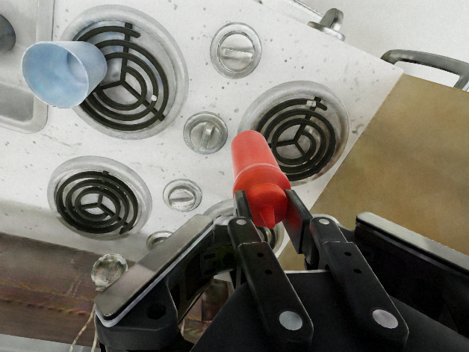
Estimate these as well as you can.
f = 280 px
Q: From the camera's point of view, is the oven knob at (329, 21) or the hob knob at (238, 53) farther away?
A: I think the oven knob.
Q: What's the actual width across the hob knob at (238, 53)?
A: Just about 3.6 centimetres.
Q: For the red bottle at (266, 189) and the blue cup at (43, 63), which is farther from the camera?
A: It would be the blue cup.
